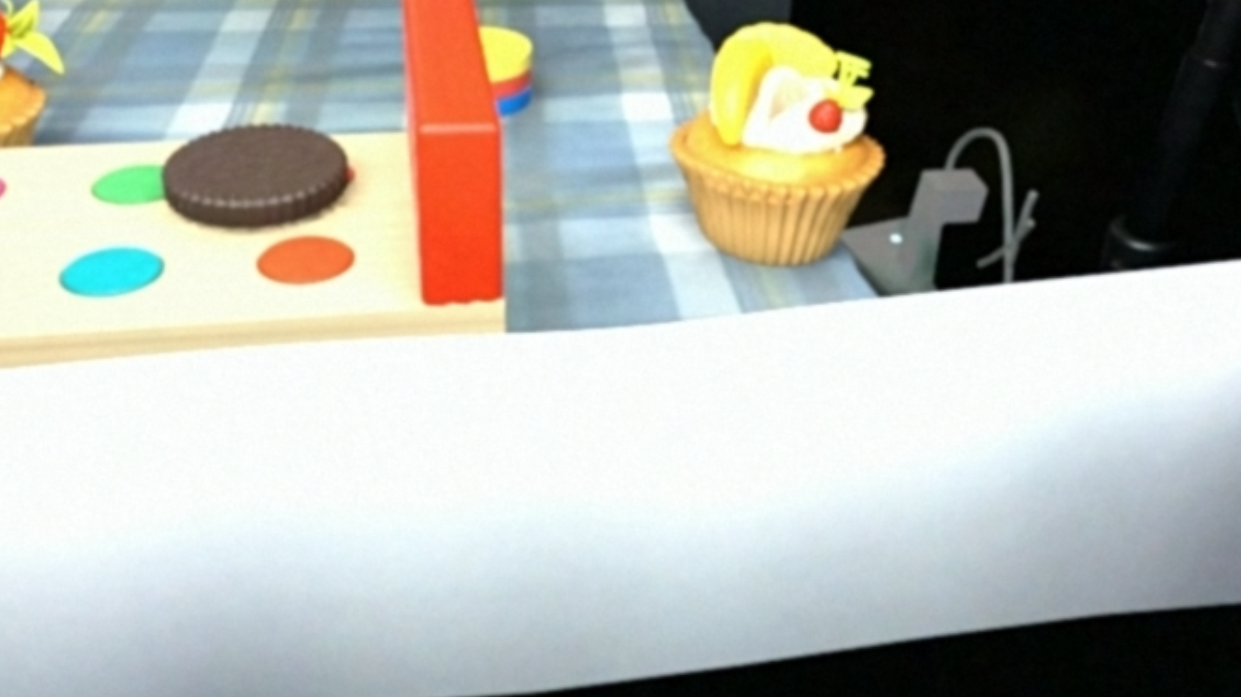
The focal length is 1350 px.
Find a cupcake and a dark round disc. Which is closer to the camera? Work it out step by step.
Cupcake: pixel (791, 174), depth ≈ 43.5 cm
Dark round disc: pixel (271, 176), depth ≈ 33.6 cm
Depths: 33.6 < 43.5
Answer: dark round disc
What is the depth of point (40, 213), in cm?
33.0
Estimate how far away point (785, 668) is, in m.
0.226
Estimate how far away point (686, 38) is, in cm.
64.7
